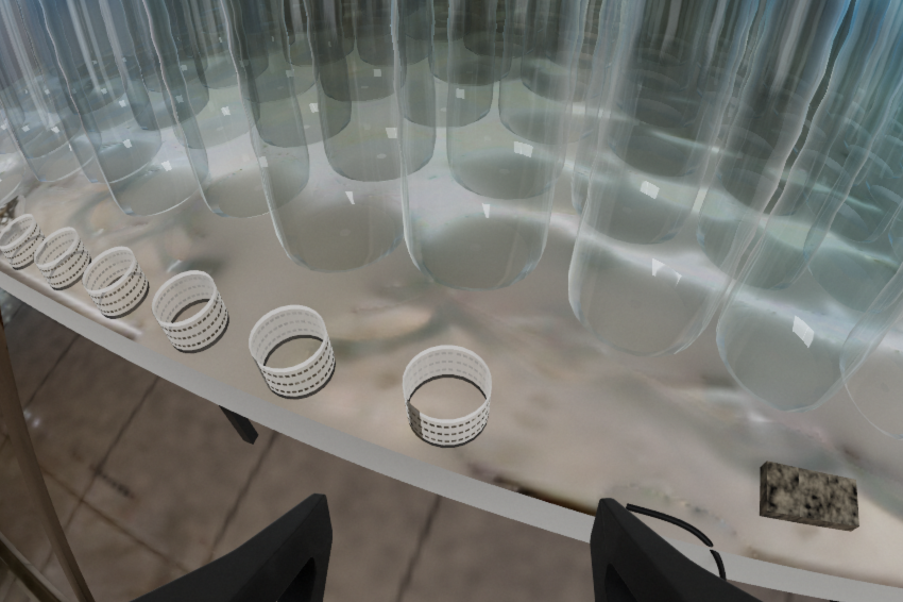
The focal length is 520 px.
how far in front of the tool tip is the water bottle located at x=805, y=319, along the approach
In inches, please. 2.7 inches.
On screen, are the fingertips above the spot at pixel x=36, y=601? Yes.
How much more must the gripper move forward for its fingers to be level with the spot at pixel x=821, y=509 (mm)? 40 millimetres.
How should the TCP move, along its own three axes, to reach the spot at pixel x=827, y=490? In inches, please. 5.8 inches to the right, 1.8 inches down, 1.9 inches forward.
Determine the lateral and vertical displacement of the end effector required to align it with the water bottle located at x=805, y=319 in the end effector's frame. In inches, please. 4.9 inches to the right, 0.8 inches up.
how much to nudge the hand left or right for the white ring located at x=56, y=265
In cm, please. 23.5 centimetres to the left.
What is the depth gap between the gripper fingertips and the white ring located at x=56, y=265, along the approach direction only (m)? 0.135 metres.
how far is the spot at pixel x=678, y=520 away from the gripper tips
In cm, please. 10.0 centimetres.
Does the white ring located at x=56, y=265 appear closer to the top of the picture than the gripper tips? Yes.
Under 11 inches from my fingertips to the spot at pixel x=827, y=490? Yes.
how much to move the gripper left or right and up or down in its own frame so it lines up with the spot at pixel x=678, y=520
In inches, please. 3.0 inches to the right, 1.9 inches down.
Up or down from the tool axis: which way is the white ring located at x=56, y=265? Up.
